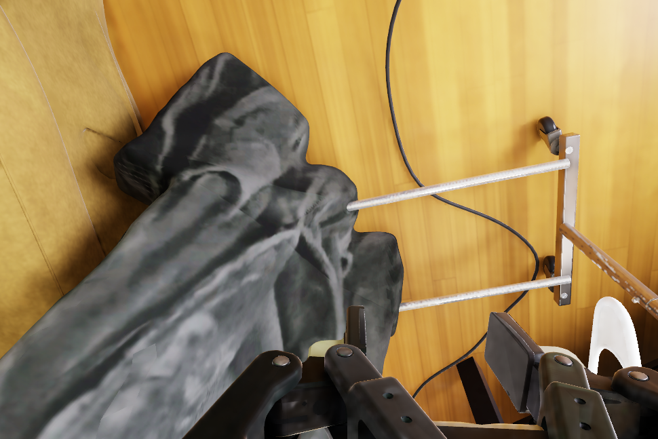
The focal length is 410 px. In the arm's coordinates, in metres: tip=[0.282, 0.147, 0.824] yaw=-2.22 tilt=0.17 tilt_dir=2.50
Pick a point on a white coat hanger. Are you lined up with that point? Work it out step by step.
White coat hanger: at (618, 337)
Going straight down, the gripper lands at: (367, 118)
Gap right in the image ≈ 0.158 m
Gap up in the image ≈ -0.066 m
Image right, in the arm's axes = (cos(yaw), sin(yaw)) = (cos(-2.22), sin(-2.22)) = (-0.605, -0.797)
Image up, in the arm's axes = (-sin(yaw), cos(yaw)) = (0.797, -0.605)
Move = gap right * image right + gap up * image up = 0.158 * (-0.605, -0.797) + (-0.066) * (0.797, -0.605) = (-0.148, -0.086) m
Target = tip + move = (0.282, 0.147) + (-0.148, -0.086) = (0.134, 0.061) m
Distance to move = sqrt((-0.148)^2 + (-0.086)^2) = 0.171 m
Lined up (within 0.02 m)? 0.171 >= 0.02, so no
